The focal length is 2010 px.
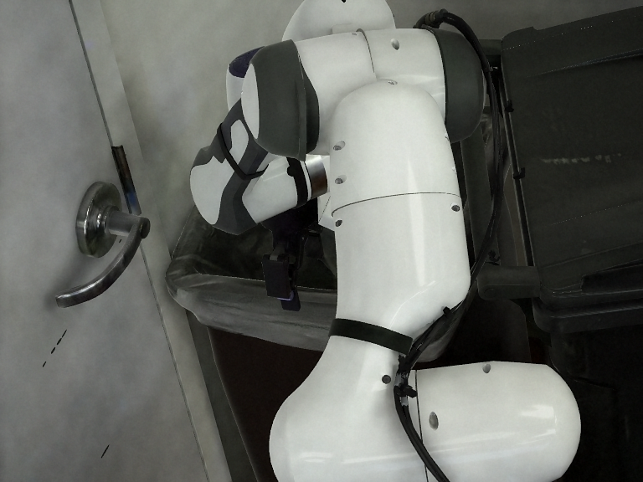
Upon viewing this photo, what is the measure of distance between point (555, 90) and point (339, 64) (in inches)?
26.48

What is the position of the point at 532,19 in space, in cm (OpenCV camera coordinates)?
(29.7, -31.2, 283.5)

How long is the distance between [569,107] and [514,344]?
0.576 meters

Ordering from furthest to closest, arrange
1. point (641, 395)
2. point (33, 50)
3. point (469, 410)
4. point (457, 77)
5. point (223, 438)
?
1. point (223, 438)
2. point (641, 395)
3. point (33, 50)
4. point (457, 77)
5. point (469, 410)

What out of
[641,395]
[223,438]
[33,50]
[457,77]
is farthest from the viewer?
[223,438]

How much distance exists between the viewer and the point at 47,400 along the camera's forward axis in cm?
230.3

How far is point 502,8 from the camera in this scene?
2842mm

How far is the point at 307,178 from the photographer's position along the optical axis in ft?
7.030

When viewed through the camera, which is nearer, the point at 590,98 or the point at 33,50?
the point at 33,50

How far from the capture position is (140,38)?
2382 mm

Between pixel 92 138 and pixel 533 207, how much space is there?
50.7 cm

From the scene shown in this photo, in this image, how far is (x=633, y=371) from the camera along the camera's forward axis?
2.259 m

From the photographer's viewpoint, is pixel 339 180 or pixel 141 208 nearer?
pixel 339 180

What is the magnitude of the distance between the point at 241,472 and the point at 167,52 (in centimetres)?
72.9

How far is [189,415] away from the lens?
268.2 centimetres

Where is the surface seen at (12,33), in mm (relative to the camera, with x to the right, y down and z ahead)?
(-322, -217, 2094)

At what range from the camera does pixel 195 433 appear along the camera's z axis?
2.707 metres

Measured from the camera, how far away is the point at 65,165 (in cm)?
224.8

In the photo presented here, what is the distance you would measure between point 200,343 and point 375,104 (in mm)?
1078

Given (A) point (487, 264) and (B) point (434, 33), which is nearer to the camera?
(B) point (434, 33)

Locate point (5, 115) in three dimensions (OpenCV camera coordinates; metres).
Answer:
(-0.332, -0.132, 2.109)

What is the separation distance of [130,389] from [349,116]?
0.909 m

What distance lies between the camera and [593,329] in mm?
2172
